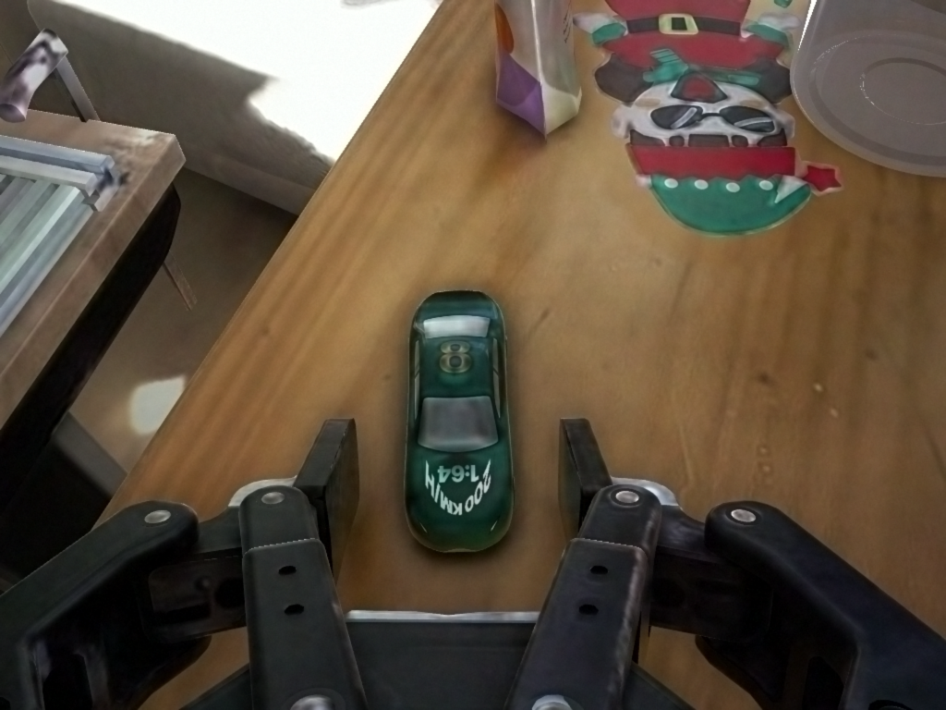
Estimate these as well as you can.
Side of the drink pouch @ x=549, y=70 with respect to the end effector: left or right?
Looks like right.
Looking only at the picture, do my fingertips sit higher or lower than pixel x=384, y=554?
In the picture, the fingertips appear higher than pixel x=384, y=554.
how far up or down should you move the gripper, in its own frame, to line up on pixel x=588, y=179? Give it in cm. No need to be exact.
For the arm to point straight at pixel x=588, y=179, its up/down shift in the end effector's frame is 6 cm up.
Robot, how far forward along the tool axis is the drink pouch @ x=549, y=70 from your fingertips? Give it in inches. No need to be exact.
4 in from the fingertips.
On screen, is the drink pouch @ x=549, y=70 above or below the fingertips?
In the image, the drink pouch @ x=549, y=70 is above the fingertips.
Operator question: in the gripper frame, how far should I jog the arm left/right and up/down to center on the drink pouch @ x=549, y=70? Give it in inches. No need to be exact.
The gripper should go 1 in to the right and 4 in up.
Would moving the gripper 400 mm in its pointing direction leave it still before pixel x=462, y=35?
No.
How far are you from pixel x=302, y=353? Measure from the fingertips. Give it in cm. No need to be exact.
Distance is 6 cm.
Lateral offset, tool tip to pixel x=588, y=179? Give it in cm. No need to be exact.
For pixel x=588, y=179: 4 cm to the right.
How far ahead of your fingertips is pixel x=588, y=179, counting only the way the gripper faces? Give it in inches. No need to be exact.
About 4 in along the axis.
